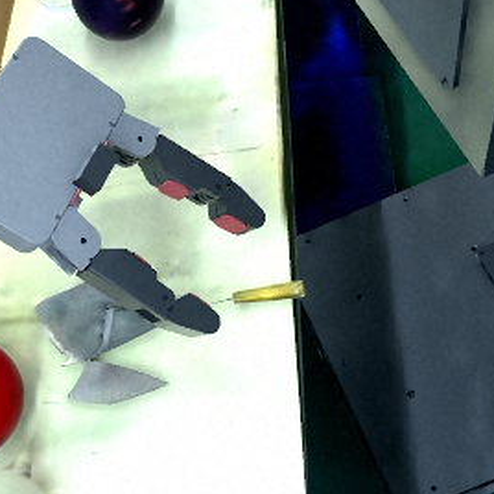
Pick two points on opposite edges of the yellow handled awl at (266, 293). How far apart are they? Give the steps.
True size ≈ 8.7 cm
Edges: (227, 299), (303, 288)
Apparent size = √((303 - 227)² + (299 - 288)²) = 77 px
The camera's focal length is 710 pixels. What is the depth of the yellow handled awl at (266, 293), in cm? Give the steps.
Depth = focal length × true size / apparent size = 710 × 8.7 / 77 = 80.2 cm
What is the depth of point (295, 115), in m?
1.69
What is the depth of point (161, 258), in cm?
84.0
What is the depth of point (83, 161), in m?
0.66
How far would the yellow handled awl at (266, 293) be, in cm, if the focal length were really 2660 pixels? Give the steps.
Depth = focal length × true size / apparent size = 2660 × 8.7 / 77 = 300.5 cm
